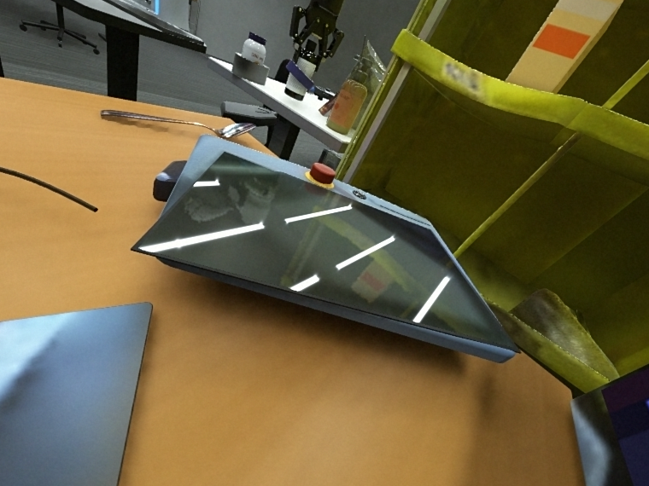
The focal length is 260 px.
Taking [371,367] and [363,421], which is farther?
[371,367]

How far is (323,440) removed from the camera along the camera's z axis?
0.130 metres

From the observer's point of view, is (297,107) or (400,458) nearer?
(400,458)

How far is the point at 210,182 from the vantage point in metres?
0.182

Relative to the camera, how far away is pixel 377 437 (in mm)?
144

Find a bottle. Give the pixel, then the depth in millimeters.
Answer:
[298, 93], 708 millimeters

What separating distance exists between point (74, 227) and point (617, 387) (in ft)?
1.301

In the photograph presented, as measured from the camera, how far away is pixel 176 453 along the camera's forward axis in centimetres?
9.9

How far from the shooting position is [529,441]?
0.638 feet

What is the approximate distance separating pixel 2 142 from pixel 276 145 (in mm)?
663

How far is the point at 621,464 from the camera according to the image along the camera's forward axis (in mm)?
168

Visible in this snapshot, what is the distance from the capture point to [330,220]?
221 millimetres

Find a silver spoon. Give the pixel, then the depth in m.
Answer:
[245, 126], 0.408 m

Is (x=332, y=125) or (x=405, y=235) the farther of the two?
(x=332, y=125)

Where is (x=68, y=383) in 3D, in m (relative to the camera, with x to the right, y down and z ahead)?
(-0.103, 0.056, 0.092)

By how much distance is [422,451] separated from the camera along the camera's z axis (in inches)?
5.93

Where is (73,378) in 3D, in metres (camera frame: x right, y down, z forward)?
(-0.103, 0.055, 0.094)

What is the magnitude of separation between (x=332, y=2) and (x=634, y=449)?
81.4 cm

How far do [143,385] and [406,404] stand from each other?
0.496 ft
